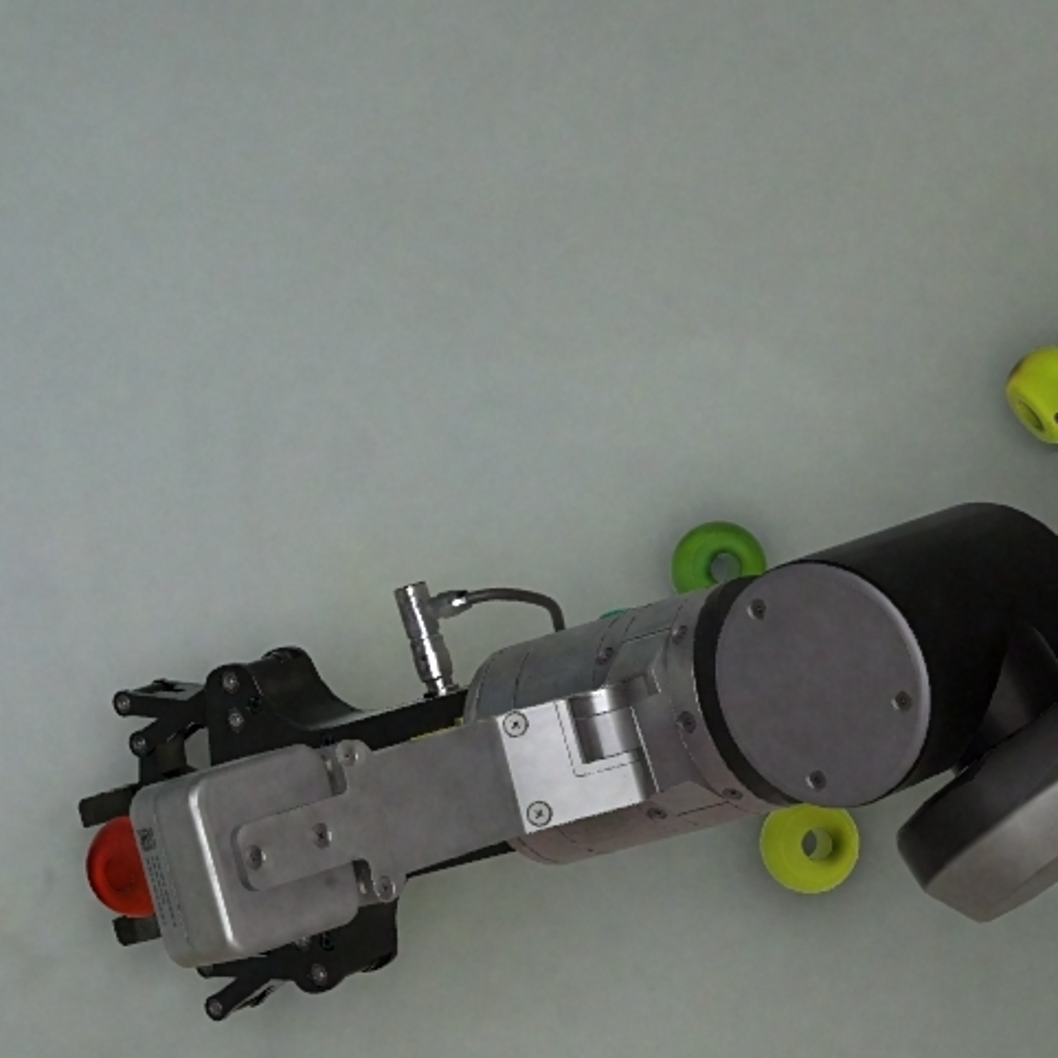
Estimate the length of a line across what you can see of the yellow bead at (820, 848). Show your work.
True size ≈ 2.8 cm
Edge pixels: (759, 848), (858, 848)
Size in the image = 858 - 759 = 99 px
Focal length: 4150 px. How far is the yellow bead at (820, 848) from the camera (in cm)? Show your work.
Depth = focal length * true size / size in the image = 4150 * 2.8 / 99 = 117.4 cm
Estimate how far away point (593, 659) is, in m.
1.010
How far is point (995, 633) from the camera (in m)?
0.950
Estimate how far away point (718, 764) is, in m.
0.986
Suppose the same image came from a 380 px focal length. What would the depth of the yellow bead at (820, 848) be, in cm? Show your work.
Depth = focal length * true size / size in the image = 380 * 2.8 / 99 = 10.7 cm
